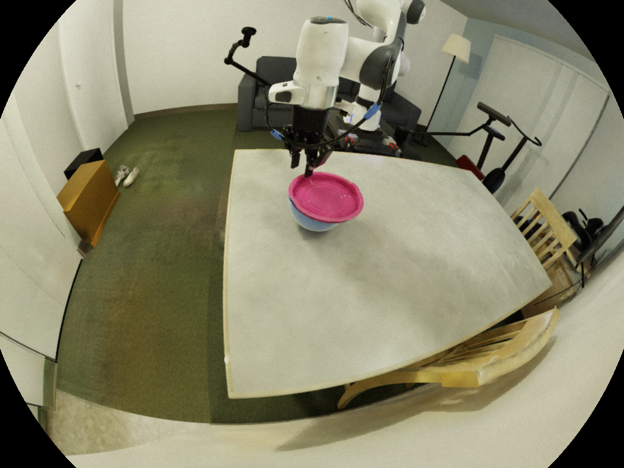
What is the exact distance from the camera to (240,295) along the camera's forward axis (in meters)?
0.42

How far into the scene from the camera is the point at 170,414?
2.277 feet

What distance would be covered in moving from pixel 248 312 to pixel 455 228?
0.68 metres

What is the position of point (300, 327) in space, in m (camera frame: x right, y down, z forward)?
(-0.021, 0.173, 0.399)

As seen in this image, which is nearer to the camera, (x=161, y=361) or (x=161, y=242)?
(x=161, y=361)

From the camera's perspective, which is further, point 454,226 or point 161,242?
point 161,242

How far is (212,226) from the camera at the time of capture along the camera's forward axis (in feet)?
4.81

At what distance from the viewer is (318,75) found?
0.33 metres

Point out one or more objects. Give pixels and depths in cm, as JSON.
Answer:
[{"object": "pink plate", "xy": [315, 195], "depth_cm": 53.1}, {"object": "wooden chair", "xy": [521, 351], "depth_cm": 25.4}]

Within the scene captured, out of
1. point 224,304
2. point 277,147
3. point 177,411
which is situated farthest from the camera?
point 277,147

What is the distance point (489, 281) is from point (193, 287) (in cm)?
137.2

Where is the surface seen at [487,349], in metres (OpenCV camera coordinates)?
(0.472, 0.311, 0.434)

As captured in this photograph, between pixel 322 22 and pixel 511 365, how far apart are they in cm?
65.2

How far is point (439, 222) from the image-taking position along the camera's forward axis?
0.67 meters

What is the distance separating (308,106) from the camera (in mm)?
388

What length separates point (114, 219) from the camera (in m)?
1.34

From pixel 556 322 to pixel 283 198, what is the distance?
0.81 meters

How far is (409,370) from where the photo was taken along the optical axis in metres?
0.41
